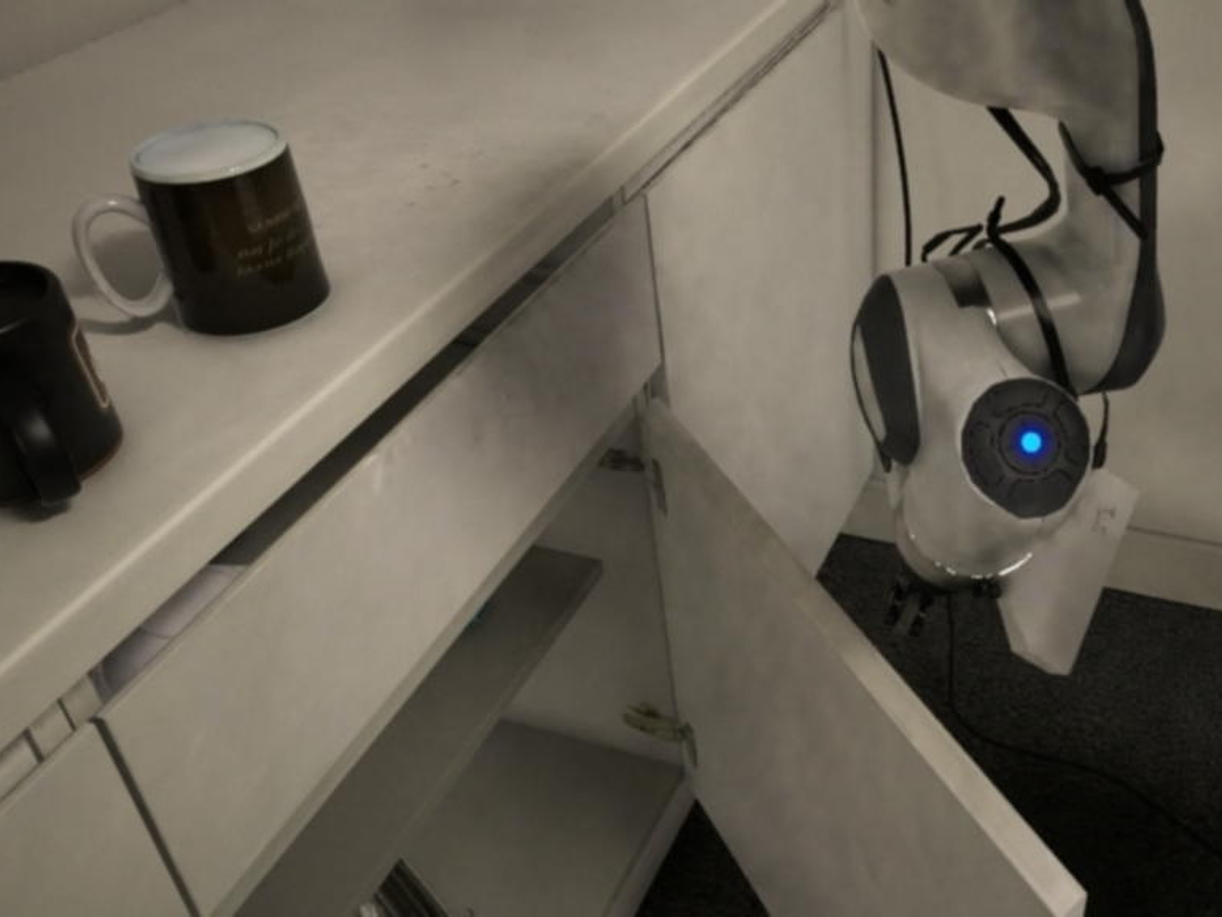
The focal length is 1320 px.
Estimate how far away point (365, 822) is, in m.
1.050
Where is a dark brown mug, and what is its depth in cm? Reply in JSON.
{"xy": [228, 210], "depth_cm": 72.4}
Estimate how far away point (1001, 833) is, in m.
0.790
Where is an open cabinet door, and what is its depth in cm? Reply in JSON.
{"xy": [759, 693], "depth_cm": 111.4}
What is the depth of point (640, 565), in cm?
129.1
